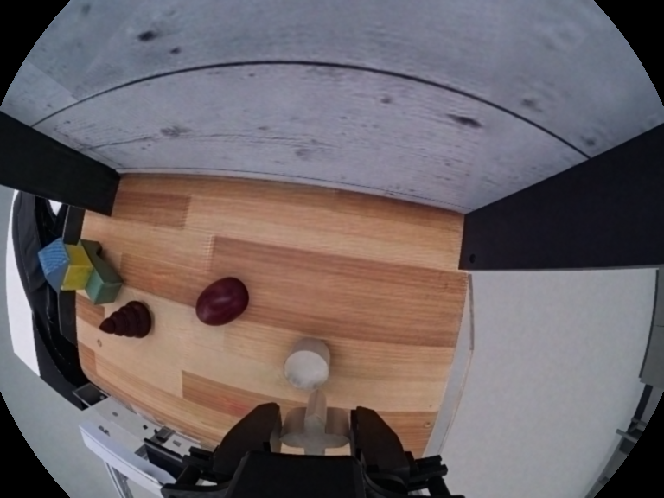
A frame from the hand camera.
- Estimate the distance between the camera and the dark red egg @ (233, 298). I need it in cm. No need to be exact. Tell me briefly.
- The depth is 16 centimeters.
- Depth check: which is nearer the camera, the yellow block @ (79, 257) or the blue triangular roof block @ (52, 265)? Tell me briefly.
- That would be the blue triangular roof block.
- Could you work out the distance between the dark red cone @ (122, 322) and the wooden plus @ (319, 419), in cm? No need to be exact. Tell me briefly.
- Roughly 17 centimeters.
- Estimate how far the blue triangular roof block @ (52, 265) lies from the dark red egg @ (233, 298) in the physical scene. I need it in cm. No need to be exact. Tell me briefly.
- Best guess: 16 centimeters.
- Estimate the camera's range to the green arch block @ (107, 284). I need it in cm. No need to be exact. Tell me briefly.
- Its depth is about 15 centimeters.
